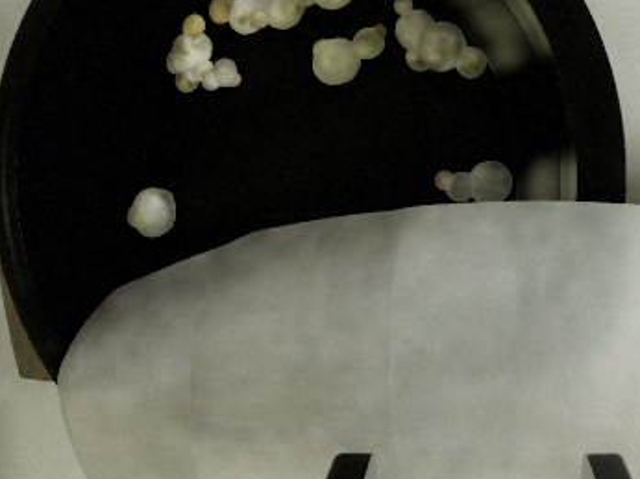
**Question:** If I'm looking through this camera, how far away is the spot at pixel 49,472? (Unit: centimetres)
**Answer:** approx. 28.0 cm

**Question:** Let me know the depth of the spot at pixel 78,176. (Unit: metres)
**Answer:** approx. 0.199 m

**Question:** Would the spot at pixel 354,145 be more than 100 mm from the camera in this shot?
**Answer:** yes

